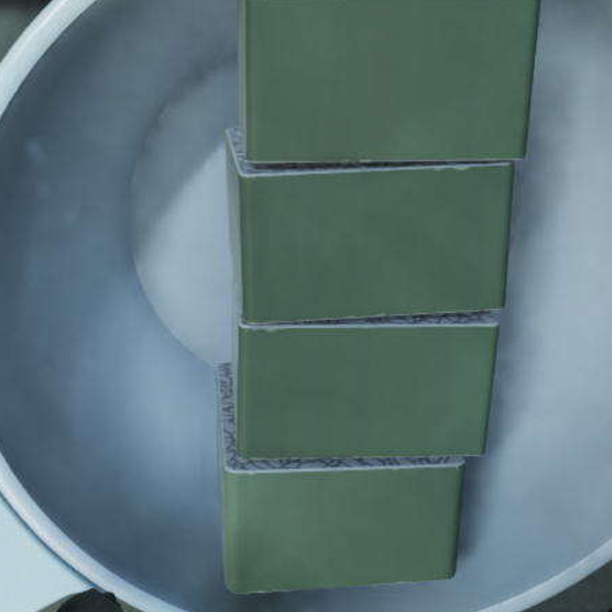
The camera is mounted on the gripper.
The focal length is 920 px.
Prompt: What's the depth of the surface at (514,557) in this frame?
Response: 0.159 m

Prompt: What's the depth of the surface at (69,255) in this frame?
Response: 0.161 m

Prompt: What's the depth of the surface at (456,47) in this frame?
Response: 0.115 m

